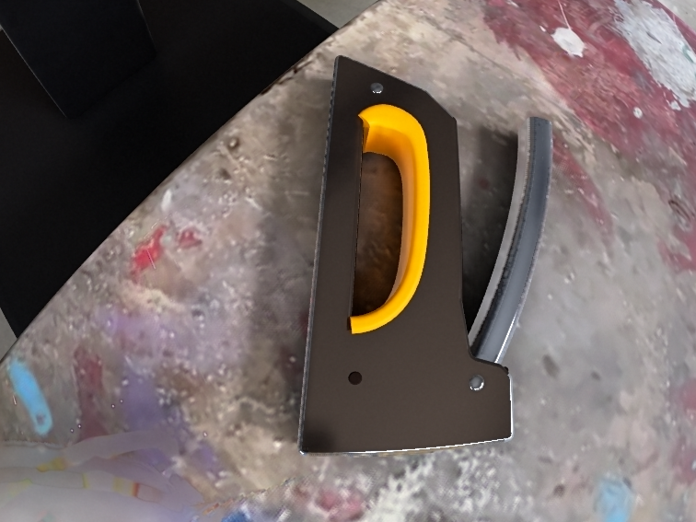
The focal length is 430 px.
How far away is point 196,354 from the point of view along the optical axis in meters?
0.17

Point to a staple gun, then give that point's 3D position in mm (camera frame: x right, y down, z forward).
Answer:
(449, 379), at (36, 43, 149)

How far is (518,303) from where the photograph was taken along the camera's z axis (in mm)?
161

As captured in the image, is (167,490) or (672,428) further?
(672,428)

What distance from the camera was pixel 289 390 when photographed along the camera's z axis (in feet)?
0.54

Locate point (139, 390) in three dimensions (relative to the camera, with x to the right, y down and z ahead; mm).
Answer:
(-84, 56, 159)

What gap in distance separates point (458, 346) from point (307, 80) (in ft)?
0.48

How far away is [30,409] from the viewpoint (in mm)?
150

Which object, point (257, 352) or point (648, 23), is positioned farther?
point (648, 23)

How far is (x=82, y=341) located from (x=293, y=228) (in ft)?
0.35

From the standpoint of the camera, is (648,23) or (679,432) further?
(648,23)

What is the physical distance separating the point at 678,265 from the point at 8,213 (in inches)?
24.73

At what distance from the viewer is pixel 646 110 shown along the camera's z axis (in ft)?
0.74

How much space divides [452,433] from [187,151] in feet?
1.35

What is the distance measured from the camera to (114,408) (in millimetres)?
156

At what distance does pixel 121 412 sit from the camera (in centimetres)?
15.6

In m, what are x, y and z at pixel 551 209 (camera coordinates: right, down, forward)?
(0.101, -0.023, 0.197)

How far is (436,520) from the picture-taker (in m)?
0.15
